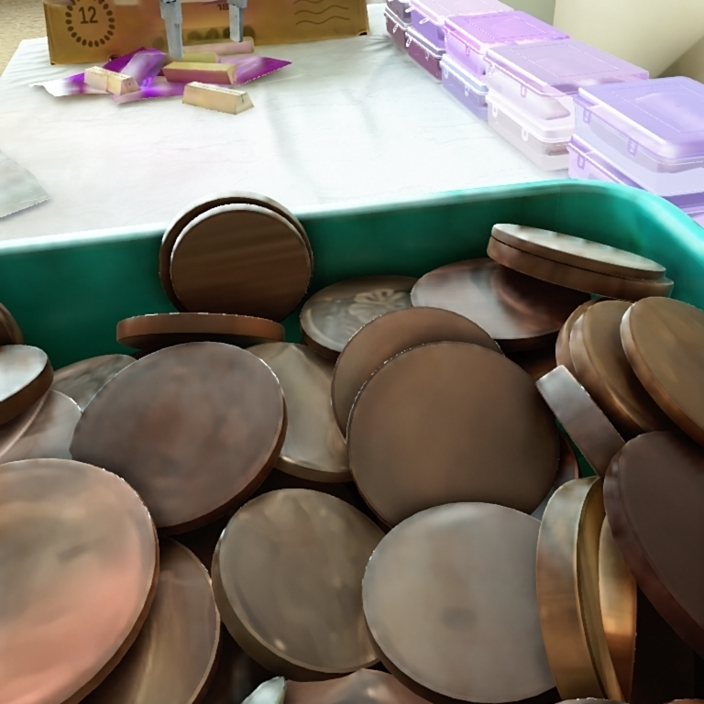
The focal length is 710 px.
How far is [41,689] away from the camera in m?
0.19

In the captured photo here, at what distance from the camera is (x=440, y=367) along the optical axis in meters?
0.28

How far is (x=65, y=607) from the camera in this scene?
0.692ft

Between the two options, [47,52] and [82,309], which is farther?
[47,52]

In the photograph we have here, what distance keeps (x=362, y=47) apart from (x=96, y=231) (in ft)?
2.75

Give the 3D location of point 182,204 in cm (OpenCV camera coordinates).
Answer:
(-15.1, -13.2, 63.2)

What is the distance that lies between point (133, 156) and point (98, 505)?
584 mm

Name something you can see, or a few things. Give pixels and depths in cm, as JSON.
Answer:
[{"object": "plain wooden block", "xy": [239, 104], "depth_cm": 83.3}, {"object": "dark brown disc", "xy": [235, 411], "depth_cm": 26.7}]

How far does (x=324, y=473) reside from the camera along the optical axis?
27.0cm

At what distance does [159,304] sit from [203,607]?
0.572 ft

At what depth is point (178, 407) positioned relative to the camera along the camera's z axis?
27.2 centimetres

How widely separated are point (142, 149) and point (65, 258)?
46.1 cm

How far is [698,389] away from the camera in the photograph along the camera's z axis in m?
0.23

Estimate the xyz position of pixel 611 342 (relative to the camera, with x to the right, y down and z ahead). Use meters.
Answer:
(0.094, -0.003, 0.255)

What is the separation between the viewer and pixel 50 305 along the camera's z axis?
350 mm

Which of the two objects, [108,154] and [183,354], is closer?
[183,354]

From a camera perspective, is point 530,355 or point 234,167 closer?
point 530,355

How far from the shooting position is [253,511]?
246mm
